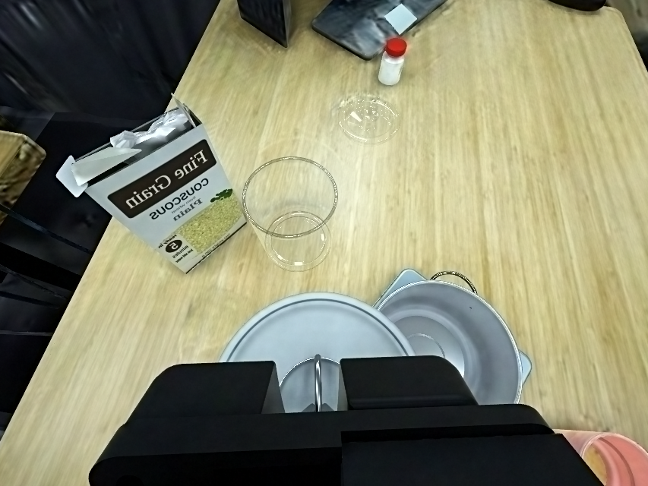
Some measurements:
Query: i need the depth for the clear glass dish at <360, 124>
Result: around 430 millimeters
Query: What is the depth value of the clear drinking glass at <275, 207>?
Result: around 350 millimeters
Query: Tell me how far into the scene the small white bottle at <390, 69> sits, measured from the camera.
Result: around 447 millimeters
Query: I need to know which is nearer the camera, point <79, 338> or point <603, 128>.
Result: point <79, 338>
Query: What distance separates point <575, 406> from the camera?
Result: around 290 millimeters
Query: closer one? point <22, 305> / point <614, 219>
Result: point <614, 219>
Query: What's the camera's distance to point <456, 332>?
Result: around 289 millimeters
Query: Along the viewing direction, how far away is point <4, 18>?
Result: around 1062 millimeters
